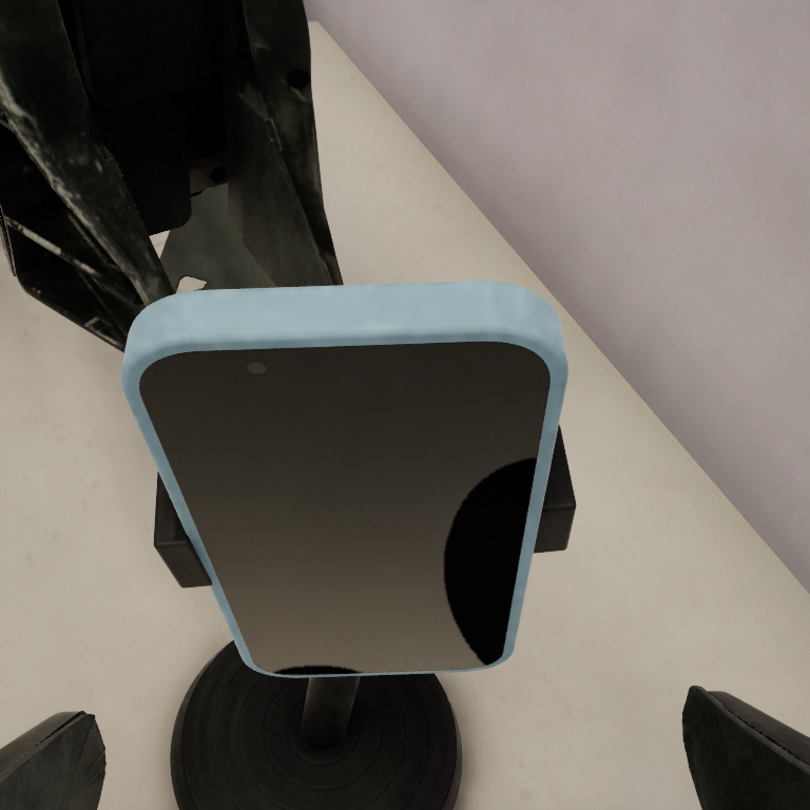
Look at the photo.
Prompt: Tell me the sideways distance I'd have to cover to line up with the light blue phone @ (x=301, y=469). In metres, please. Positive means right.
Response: -0.016

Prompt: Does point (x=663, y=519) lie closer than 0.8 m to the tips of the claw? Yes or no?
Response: Yes

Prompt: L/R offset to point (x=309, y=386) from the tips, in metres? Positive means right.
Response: -0.013

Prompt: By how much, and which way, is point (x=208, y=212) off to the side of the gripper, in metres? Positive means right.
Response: -0.088

